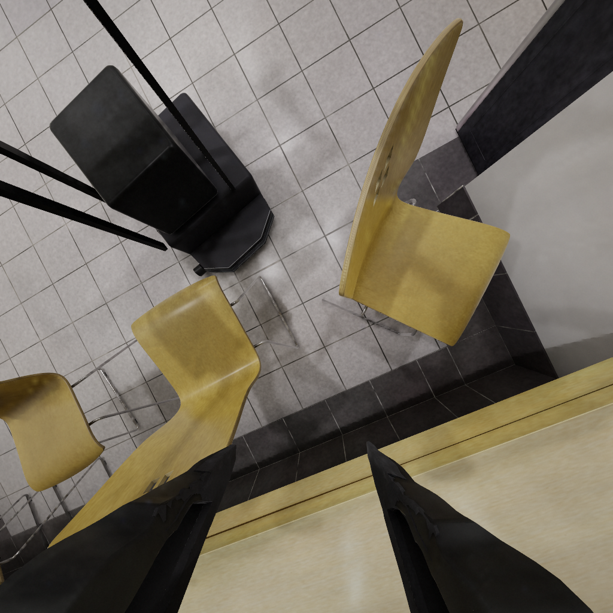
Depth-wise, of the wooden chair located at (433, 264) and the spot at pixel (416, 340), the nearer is the wooden chair located at (433, 264).
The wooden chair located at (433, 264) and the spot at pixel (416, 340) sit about 605 millimeters from each other.
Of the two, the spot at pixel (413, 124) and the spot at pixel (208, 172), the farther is the spot at pixel (208, 172).
